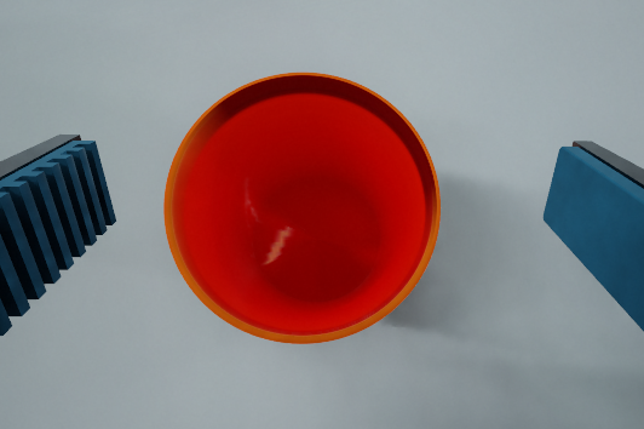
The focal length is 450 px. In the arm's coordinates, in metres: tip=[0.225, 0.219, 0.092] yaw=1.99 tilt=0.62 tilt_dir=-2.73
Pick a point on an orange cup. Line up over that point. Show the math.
Orange cup: at (308, 156)
Going straight down, the gripper lands at: (334, 240)
Offset right in the image ≈ -0.010 m
Offset up in the image ≈ 0.027 m
Image right, in the arm's axes = (cos(yaw), sin(yaw)) = (cos(1.99), sin(1.99)) = (-0.407, 0.913)
Image up, in the arm's axes = (-sin(yaw), cos(yaw)) = (-0.913, -0.407)
Move = offset right * image right + offset up * image up = -0.010 * (-0.407, 0.913) + 0.027 * (-0.913, -0.407) = (-0.021, -0.020) m
New position = tip + move = (0.225, 0.219) + (-0.021, -0.020) = (0.204, 0.199) m
Distance to move = sqrt((-0.021)^2 + (-0.020)^2) = 0.029 m
Lined up to begin with (within 0.02 m)? 0.029 >= 0.02, so no
